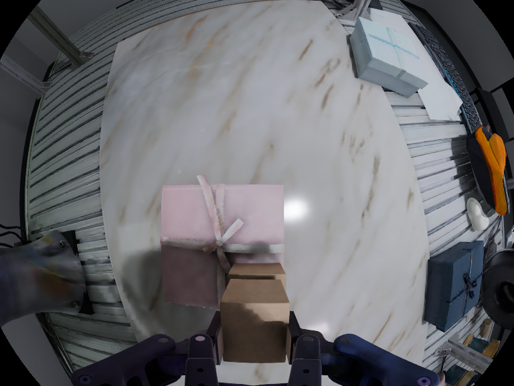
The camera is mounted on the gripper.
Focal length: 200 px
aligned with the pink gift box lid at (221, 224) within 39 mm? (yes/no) no
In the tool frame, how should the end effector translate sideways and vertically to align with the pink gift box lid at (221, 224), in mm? 39 mm left, 70 mm up
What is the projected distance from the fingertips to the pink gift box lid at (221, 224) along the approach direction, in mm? about 88 mm
